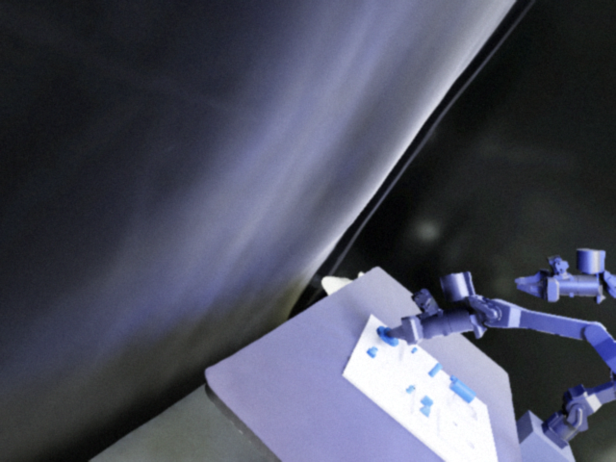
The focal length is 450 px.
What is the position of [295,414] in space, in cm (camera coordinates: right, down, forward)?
(-1.9, 28.6, 69.5)

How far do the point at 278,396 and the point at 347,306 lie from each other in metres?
0.522

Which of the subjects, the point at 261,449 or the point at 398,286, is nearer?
the point at 261,449

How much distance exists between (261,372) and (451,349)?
35.17 inches

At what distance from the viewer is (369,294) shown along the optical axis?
139.7 cm

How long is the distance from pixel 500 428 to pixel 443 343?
0.338m

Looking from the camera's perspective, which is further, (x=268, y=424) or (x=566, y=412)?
(x=566, y=412)

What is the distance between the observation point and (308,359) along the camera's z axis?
0.853 meters

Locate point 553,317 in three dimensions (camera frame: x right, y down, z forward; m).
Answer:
(0.496, 0.174, 0.897)

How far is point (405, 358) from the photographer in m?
1.088

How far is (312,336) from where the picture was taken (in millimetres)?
940

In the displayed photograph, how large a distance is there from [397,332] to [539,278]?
0.570m

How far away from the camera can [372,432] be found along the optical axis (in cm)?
77.9

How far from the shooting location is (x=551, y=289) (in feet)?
3.949

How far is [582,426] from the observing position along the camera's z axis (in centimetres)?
124.3

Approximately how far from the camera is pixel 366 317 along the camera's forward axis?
3.995ft

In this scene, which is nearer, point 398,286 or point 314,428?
point 314,428
